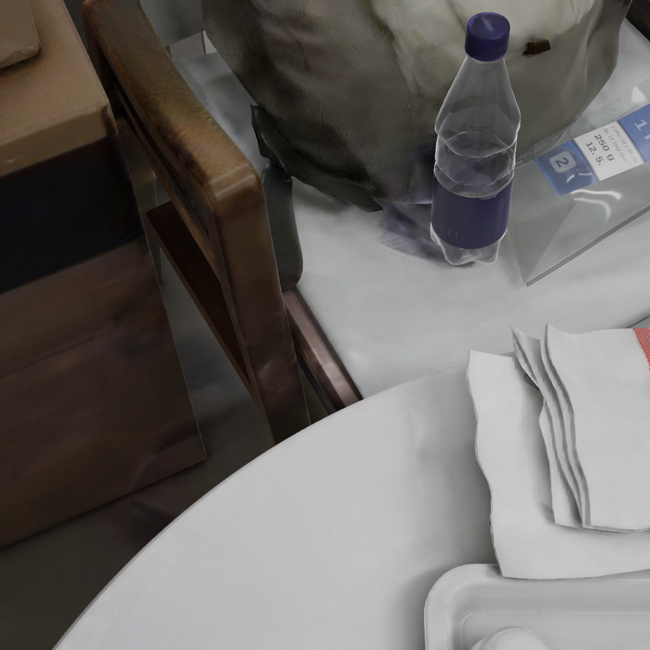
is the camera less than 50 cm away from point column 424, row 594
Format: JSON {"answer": false}
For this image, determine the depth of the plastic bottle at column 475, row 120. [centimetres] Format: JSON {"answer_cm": 84.1}
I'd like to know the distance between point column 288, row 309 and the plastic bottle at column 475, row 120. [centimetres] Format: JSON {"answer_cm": 21.2}
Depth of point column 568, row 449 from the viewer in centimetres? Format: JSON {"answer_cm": 66.0}
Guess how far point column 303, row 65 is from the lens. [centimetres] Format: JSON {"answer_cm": 93.6}
